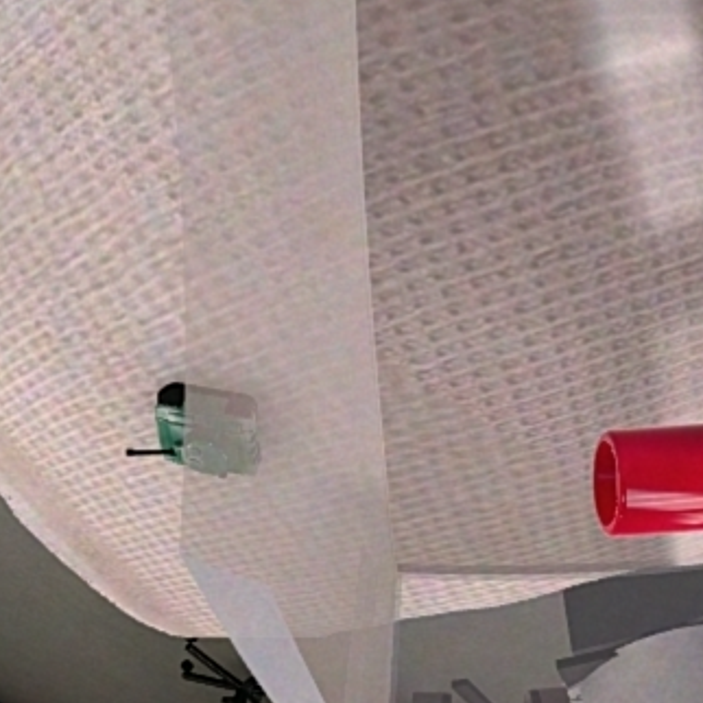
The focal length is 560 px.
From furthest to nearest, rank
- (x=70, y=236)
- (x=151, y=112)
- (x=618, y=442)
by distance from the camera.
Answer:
1. (x=70, y=236)
2. (x=151, y=112)
3. (x=618, y=442)

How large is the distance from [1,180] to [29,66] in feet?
0.17

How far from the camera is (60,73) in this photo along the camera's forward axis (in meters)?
0.18

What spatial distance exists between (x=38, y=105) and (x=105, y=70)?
36 mm

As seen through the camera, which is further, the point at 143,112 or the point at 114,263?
the point at 114,263

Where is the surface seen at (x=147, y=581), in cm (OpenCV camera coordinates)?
(-15.3, 16.4, 36.8)

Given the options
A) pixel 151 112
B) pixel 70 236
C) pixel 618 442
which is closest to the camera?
pixel 618 442

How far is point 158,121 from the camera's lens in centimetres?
18.5

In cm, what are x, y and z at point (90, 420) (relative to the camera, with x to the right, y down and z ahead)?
(-14.0, 3.6, 27.8)

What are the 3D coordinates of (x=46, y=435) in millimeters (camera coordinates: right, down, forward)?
(-178, 47, 292)

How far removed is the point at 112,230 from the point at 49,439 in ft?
0.49

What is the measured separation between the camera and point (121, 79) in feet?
0.58

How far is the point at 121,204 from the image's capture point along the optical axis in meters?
0.21

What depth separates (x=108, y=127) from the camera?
18.8 cm

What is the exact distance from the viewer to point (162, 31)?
16.6 centimetres

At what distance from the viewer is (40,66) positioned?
176mm

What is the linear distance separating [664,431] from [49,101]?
228 mm

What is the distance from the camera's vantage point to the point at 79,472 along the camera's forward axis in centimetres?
30.6

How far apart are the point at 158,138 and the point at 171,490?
0.19 m

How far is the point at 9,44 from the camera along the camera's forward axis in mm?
171

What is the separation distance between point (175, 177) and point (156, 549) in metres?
0.25

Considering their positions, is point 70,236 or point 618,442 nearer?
point 618,442
